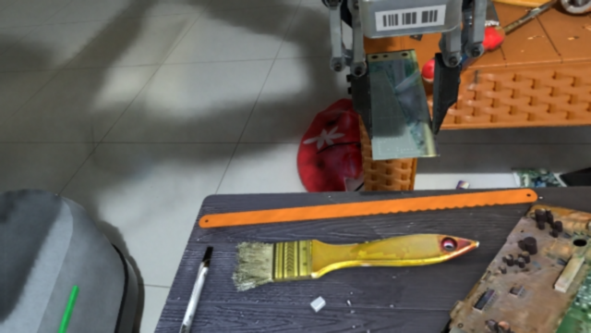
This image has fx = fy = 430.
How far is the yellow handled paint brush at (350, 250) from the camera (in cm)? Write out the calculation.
True size ≈ 17.9 cm
Endpoints: (235, 267), (453, 236)
Apparent size = √((453 − 235)² + (267 − 236)²) = 220 px
Distance = focal length × true size ÷ apparent size = 430 × 17.9 ÷ 220 = 35.0 cm
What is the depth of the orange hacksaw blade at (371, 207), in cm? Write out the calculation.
True size ≈ 30.5 cm
Endpoints: (199, 221), (536, 194)
Apparent size = √((536 − 199)² + (221 − 194)²) = 338 px
Distance = focal length × true size ÷ apparent size = 430 × 30.5 ÷ 338 = 38.8 cm
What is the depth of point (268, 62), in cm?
141.3
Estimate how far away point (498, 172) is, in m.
0.904
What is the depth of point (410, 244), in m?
0.350
